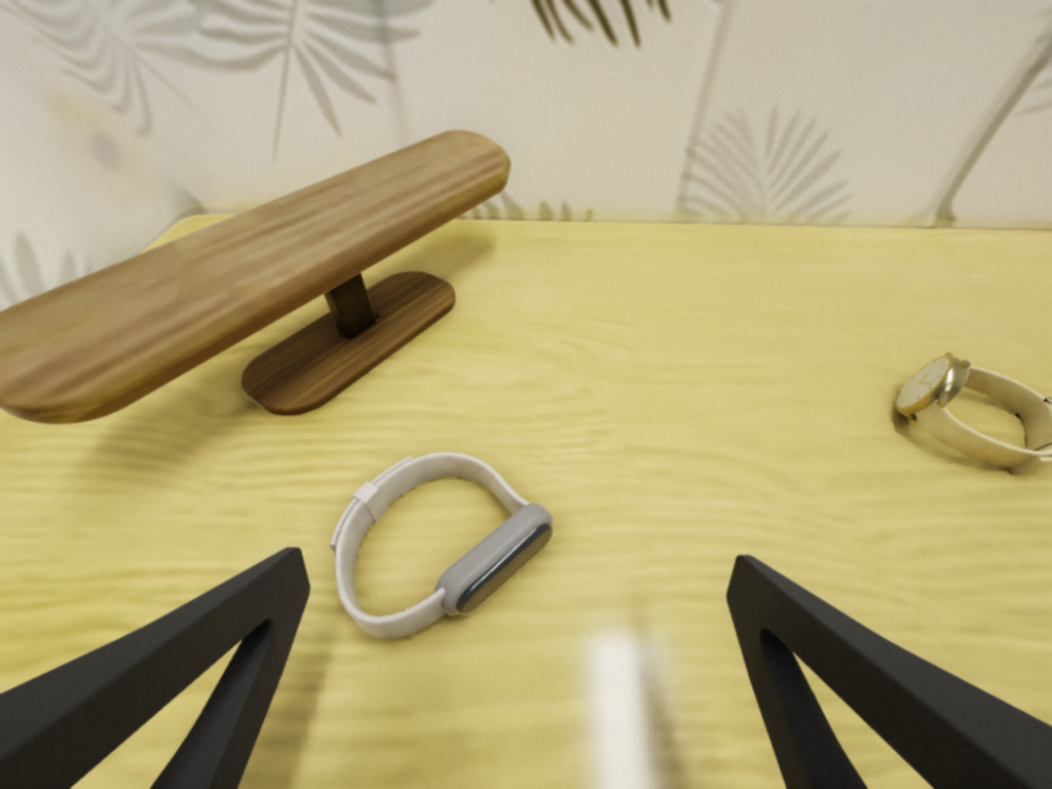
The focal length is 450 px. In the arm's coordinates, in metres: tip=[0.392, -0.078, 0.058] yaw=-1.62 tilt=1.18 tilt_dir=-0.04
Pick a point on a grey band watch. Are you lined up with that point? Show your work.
Grey band watch: pixel (505, 559)
Where the gripper would land, going straight down: (521, 643)
Gap right in the picture ≈ -0.006 m
Gap up in the picture ≈ 0.021 m
Picture right, in the arm's axes = (cos(yaw), sin(yaw)) = (cos(-1.62), sin(-1.62)) = (-0.049, -0.999)
Picture up, in the arm's axes = (-sin(yaw), cos(yaw)) = (0.999, -0.049)
Move = gap right × picture right + gap up × picture up = -0.006 × (-0.049, -0.999) + 0.021 × (0.999, -0.049) = (0.021, 0.005) m
New position = tip + move = (0.392, -0.078) + (0.021, 0.005) = (0.413, -0.073) m
Length of the move = √(0.021² + 0.005²) = 0.022 m
Lined up (within 0.02 m)? 0.022 ≥ 0.02, so no
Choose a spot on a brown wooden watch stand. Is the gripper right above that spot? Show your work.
Brown wooden watch stand: pixel (102, 322)
Where the gripper would land, going straight down: (521, 643)
Gap right in the picture ≈ -0.149 m
Gap up in the picture ≈ 0.083 m
Picture right, in the arm's axes = (cos(yaw), sin(yaw)) = (cos(-1.62), sin(-1.62)) = (-0.049, -0.999)
Picture up, in the arm's axes = (-sin(yaw), cos(yaw)) = (0.999, -0.049)
Move = gap right × picture right + gap up × picture up = -0.149 × (-0.049, -0.999) + 0.083 × (0.999, -0.049) = (0.090, 0.145) m
New position = tip + move = (0.392, -0.078) + (0.090, 0.145) = (0.482, 0.067) m
Length of the move = √(0.090² + 0.145²) = 0.171 m
Lined up (within 0.02 m)? 0.171 ≥ 0.02, so no
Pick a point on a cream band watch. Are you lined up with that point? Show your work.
Cream band watch: pixel (925, 386)
Where the gripper would land, going straight down: (521, 643)
Gap right in the picture ≈ 0.181 m
Gap up in the picture ≈ 0.102 m
Picture right, in the arm's axes = (cos(yaw), sin(yaw)) = (cos(-1.62), sin(-1.62)) = (-0.049, -0.999)
Picture up, in the arm's axes = (-sin(yaw), cos(yaw)) = (0.999, -0.049)
Move = gap right × picture right + gap up × picture up = 0.181 × (-0.049, -0.999) + 0.102 × (0.999, -0.049) = (0.093, -0.186) m
New position = tip + move = (0.392, -0.078) + (0.093, -0.186) = (0.485, -0.264) m
Length of the move = √(0.093² + (-0.186)²) = 0.208 m
Lined up (within 0.02 m)? 0.208 ≥ 0.02, so no
